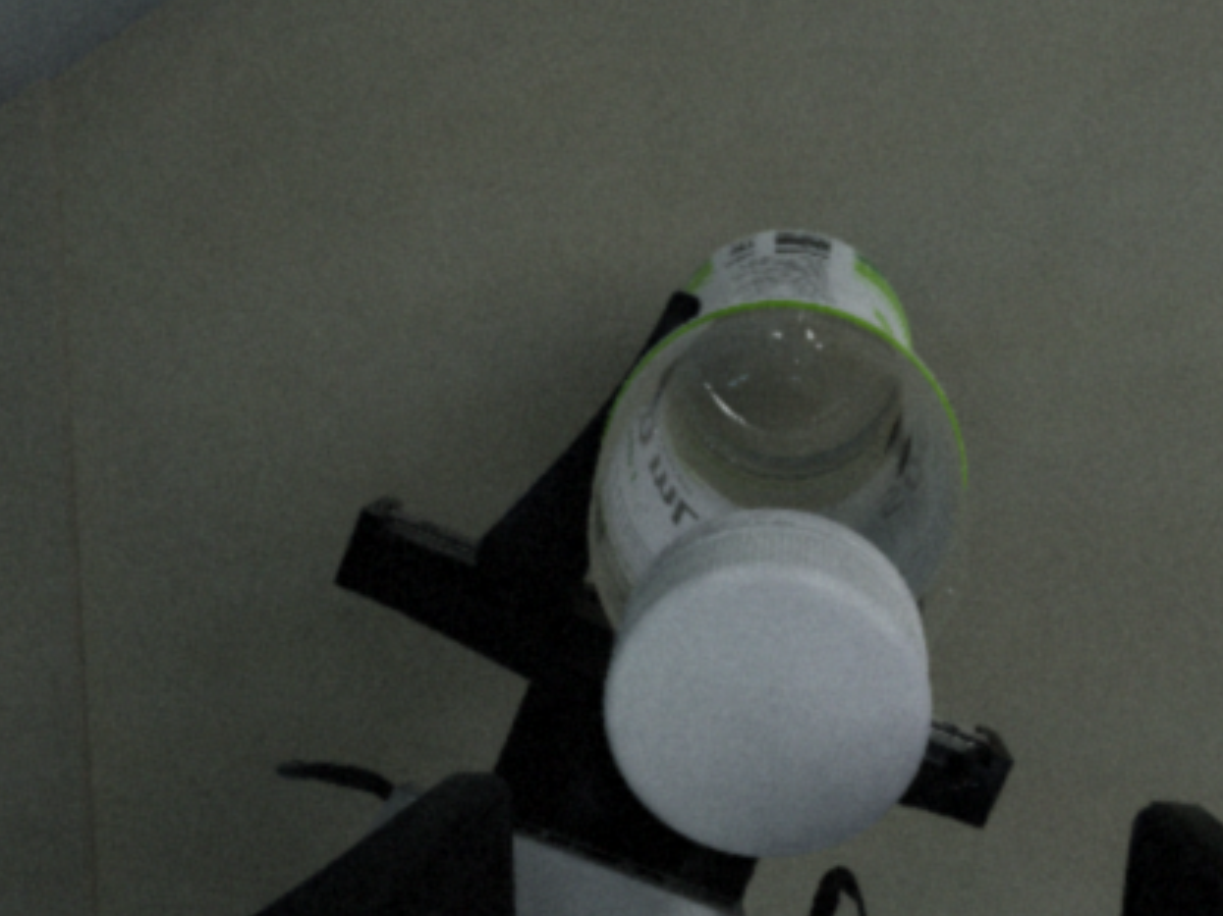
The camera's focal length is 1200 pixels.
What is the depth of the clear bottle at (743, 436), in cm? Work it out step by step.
Physical size ≈ 6.0 cm
Opposite edges: (604, 432), (963, 443)
Apparent size = √((963 - 604)² + (443 - 432)²) = 359 px
Distance = focal length · physical size / apparent size = 1200 · 6.0 / 359 = 20.1 cm
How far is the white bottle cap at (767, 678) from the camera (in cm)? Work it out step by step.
Physical size ≈ 4.1 cm
Opposite edges: (767, 521), (767, 856)
Apparent size = 856 - 521 = 335 px
Distance = focal length · physical size / apparent size = 1200 · 4.1 / 335 = 14.7 cm
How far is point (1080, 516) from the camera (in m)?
0.36
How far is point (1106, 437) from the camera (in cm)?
35.6
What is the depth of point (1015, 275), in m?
0.37
